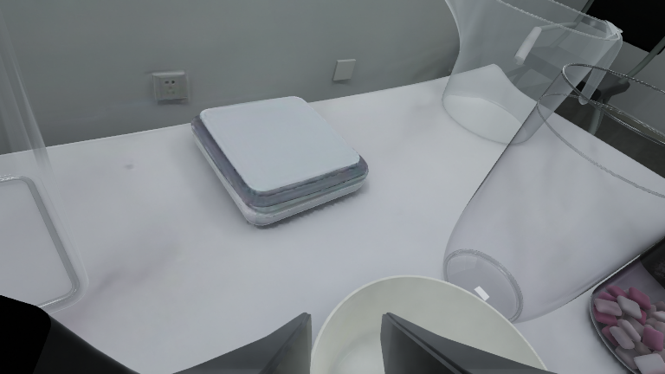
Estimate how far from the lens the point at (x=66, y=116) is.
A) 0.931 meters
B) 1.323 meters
A
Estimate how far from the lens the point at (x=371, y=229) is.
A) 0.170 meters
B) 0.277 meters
B
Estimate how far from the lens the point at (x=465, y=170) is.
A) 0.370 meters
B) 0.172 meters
A
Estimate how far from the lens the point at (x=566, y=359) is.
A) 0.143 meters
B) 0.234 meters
B
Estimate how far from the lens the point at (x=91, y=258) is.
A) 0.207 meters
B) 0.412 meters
A
